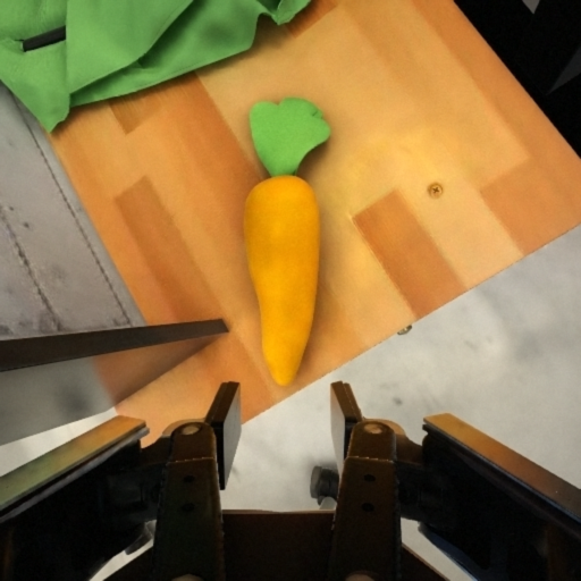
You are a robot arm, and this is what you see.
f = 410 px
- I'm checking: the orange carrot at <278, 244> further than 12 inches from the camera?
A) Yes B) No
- B
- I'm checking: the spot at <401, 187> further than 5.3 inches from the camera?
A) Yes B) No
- A
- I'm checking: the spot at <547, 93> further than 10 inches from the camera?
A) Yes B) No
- A
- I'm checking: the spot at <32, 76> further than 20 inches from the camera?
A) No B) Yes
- A
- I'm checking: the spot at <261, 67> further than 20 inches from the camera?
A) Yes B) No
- B
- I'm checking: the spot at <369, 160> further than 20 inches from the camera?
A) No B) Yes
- A
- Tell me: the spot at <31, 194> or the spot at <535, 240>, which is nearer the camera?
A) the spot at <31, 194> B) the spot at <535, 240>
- B
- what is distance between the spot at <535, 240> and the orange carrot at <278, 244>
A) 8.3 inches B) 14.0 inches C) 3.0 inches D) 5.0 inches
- D
